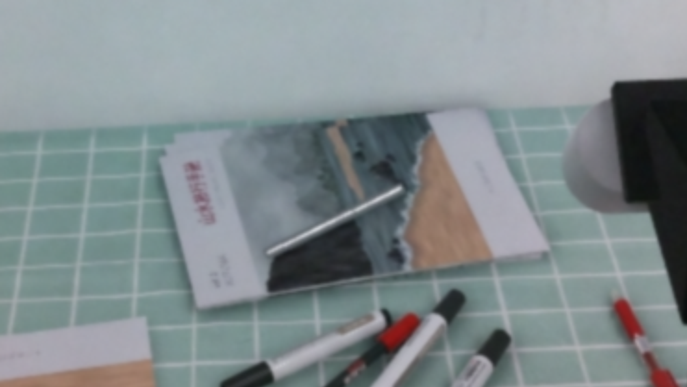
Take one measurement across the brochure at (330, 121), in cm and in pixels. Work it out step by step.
Real size ~ 23.6 cm
Edge pixels: (174, 138), (434, 111)
Size in the image = sqrt((434 - 174)**2 + (138 - 111)**2) = 261 px
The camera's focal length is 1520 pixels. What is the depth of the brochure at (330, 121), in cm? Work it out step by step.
Distance from the camera = focal length * real size / size in the image = 1520 * 23.6 / 261 = 137.4 cm
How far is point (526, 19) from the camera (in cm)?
132.9
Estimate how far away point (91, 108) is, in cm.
138.1
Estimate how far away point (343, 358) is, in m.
1.116
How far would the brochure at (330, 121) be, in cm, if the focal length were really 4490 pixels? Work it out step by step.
Distance from the camera = focal length * real size / size in the image = 4490 * 23.6 / 261 = 406.0 cm
